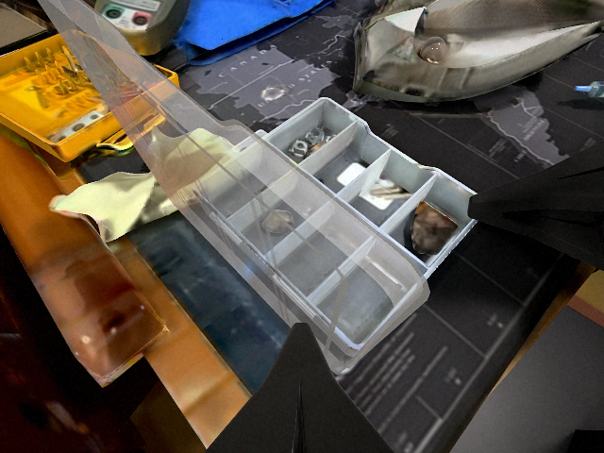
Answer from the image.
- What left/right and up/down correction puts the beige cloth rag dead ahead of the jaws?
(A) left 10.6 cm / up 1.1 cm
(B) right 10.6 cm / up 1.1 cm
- (A)
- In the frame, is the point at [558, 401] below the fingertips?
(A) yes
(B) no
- (A)
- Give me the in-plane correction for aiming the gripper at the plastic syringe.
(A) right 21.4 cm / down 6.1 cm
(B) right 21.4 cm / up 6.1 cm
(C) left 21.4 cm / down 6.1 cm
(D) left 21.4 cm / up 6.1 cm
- (B)
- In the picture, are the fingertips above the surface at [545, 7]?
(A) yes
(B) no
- (B)
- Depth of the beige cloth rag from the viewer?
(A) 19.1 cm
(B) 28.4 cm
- (A)
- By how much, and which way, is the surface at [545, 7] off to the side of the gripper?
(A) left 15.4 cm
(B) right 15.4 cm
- (B)
